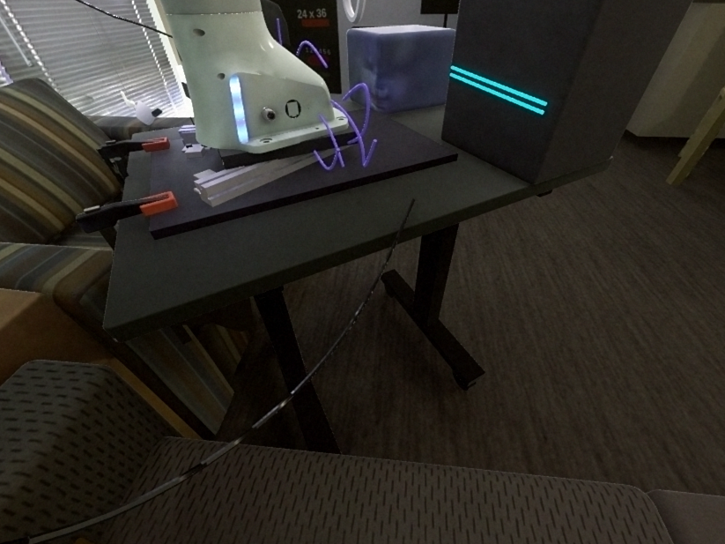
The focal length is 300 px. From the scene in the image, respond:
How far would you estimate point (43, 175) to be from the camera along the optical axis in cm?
83.9

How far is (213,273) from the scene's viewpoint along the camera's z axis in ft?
1.02

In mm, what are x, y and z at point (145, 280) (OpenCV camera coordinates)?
(-213, 7, 308)

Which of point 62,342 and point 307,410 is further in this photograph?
point 307,410

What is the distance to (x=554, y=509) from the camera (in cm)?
39.0

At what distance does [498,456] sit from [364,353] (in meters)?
0.49

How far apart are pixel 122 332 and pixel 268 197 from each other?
0.21m

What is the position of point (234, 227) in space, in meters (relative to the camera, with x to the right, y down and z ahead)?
(-0.153, -0.056, 0.372)

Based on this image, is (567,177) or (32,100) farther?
(32,100)

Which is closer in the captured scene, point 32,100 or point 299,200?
point 299,200

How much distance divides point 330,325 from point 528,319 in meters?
0.77

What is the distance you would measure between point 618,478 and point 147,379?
3.822 ft

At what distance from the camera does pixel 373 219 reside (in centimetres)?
37.4

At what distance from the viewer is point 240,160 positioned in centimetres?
40.0

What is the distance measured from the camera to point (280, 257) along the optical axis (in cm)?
32.7

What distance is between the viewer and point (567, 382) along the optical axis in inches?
38.42

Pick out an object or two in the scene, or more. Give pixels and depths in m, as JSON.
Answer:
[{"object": "dark grey box", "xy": [507, 107], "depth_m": 0.411}]

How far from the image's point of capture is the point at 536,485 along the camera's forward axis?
0.41 meters
